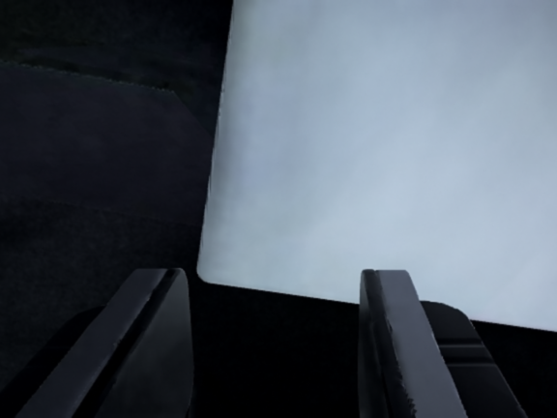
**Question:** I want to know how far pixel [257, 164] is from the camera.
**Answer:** 13.5 cm

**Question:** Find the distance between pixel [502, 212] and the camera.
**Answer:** 13.9 cm

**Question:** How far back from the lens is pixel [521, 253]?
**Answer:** 14.3 cm

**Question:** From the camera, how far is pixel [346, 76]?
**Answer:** 12.9 cm

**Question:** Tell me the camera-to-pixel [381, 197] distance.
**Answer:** 13.8 cm

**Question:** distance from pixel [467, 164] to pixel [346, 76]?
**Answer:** 4.2 cm

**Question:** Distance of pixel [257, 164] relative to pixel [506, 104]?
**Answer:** 6.9 cm

